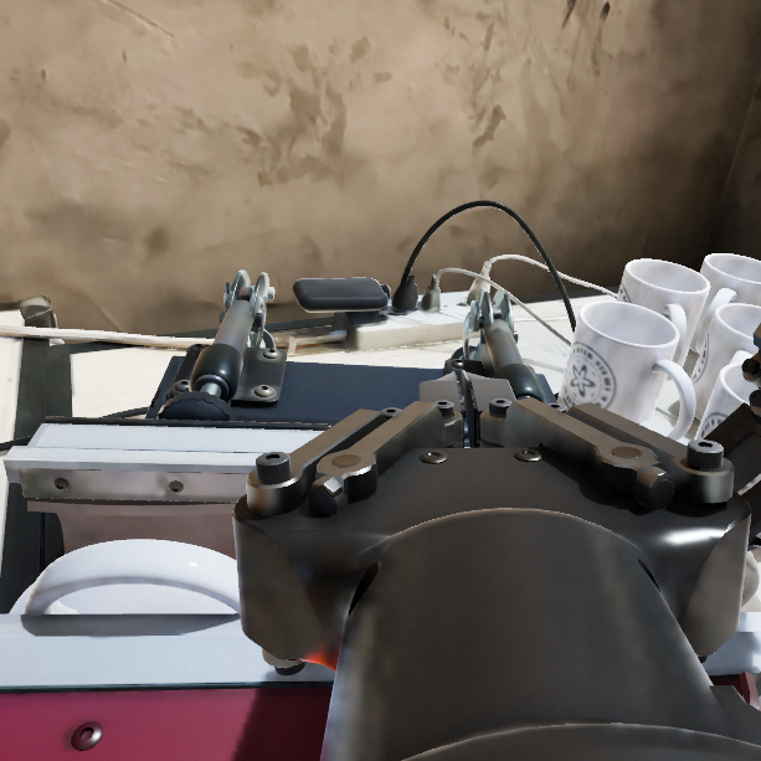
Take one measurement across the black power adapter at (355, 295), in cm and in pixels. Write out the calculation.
Real size ≈ 9.5 cm
Edge pixels: (294, 295), (390, 295)
Apparent size = 390 - 294 = 96 px
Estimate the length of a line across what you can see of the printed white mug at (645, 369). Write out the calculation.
Real size ≈ 10.1 cm
Edge pixels: (569, 348), (691, 382)
Apparent size = √((691 - 569)² + (382 - 348)²) = 127 px
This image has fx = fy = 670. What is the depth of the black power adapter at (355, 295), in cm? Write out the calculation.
Distance from the camera = focal length × real size / apparent size = 670 × 9.5 / 96 = 66.3 cm
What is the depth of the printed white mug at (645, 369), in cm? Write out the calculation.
Distance from the camera = focal length × real size / apparent size = 670 × 10.1 / 127 = 53.3 cm
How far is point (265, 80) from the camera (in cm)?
70.6
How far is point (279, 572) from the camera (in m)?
0.111
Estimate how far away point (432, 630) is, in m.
0.073
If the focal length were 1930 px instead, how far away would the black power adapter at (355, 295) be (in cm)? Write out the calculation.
Distance from the camera = focal length × real size / apparent size = 1930 × 9.5 / 96 = 191.0 cm
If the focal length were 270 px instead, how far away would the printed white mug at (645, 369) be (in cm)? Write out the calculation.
Distance from the camera = focal length × real size / apparent size = 270 × 10.1 / 127 = 21.5 cm
